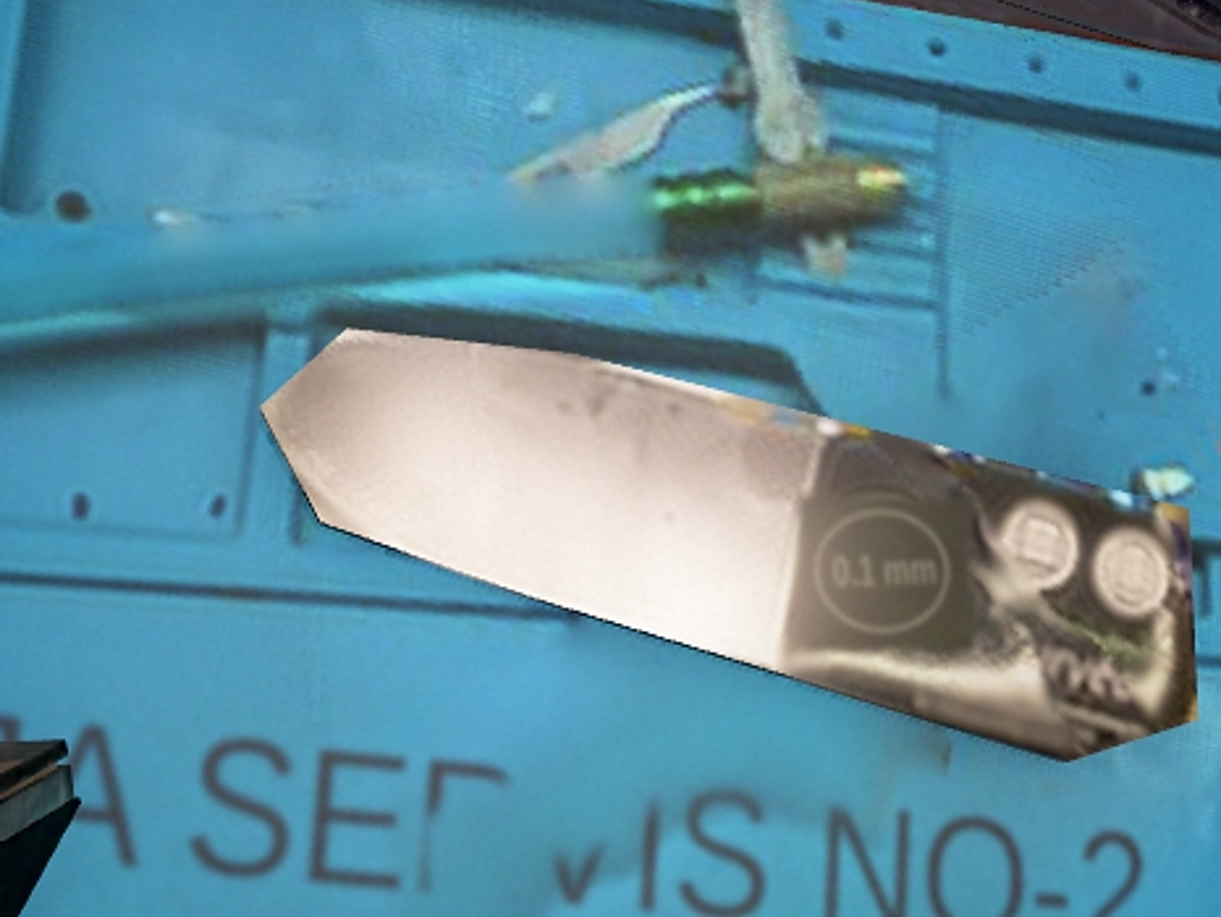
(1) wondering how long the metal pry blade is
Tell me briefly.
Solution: Best guess, 12.1 cm.
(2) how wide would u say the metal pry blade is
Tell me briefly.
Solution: 3.2 cm, roughly.
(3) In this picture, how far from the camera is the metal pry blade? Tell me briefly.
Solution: Somewhere near 23.9 cm.
